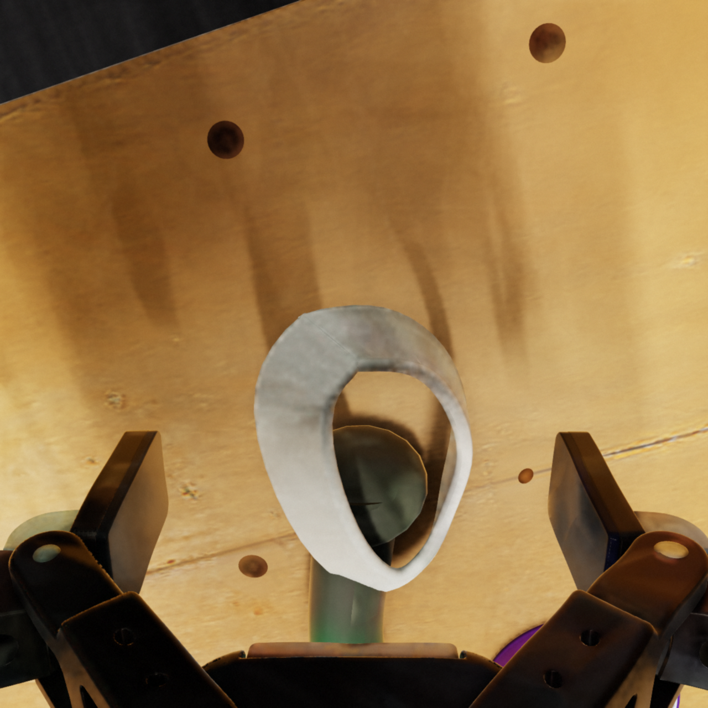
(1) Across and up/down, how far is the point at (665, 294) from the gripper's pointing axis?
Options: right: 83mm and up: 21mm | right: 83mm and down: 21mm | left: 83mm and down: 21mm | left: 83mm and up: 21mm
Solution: right: 83mm and up: 21mm
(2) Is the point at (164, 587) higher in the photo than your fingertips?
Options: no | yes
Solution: no
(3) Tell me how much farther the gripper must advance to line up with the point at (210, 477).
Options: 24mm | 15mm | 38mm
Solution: 38mm
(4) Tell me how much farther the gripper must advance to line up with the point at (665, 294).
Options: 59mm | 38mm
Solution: 38mm
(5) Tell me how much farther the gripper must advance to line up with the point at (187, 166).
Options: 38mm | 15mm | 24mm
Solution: 38mm
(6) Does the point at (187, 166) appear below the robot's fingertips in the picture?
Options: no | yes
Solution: no
